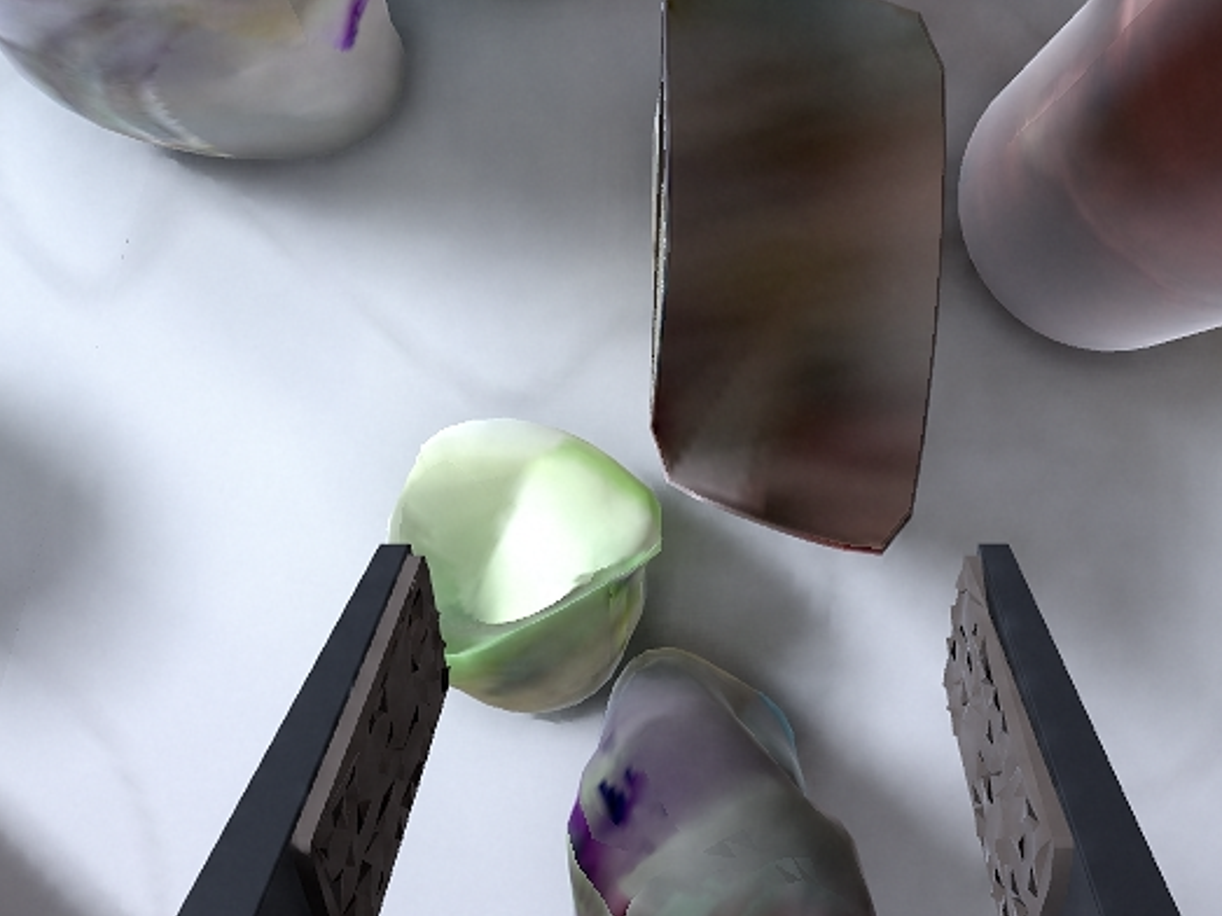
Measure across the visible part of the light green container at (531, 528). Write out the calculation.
Real size: about 6.8 cm
Endpoints: (460, 689), (573, 434)
Apparent size = sqrt((573 - 460)^2 + (689 - 434)^2) = 279 px
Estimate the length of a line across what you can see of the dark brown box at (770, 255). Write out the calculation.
Real size: about 4.7 cm
Endpoints: (651, 248), (941, 266)
Apparent size = sqrt((941 - 651)^2 + (266 - 248)^2) = 291 px
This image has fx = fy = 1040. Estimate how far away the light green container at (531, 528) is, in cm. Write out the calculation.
Depth = focal length * real size / apparent size = 1040 * 6.8 / 279 = 25.3 cm
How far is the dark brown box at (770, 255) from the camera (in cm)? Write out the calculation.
Depth = focal length * real size / apparent size = 1040 * 4.7 / 291 = 16.8 cm
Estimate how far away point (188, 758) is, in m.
0.274
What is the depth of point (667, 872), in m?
0.197
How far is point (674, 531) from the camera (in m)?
0.280
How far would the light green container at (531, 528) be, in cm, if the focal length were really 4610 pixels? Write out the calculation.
Depth = focal length * real size / apparent size = 4610 * 6.8 / 279 = 112.4 cm
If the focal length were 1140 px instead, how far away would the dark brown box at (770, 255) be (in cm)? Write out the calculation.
Depth = focal length * real size / apparent size = 1140 * 4.7 / 291 = 18.4 cm
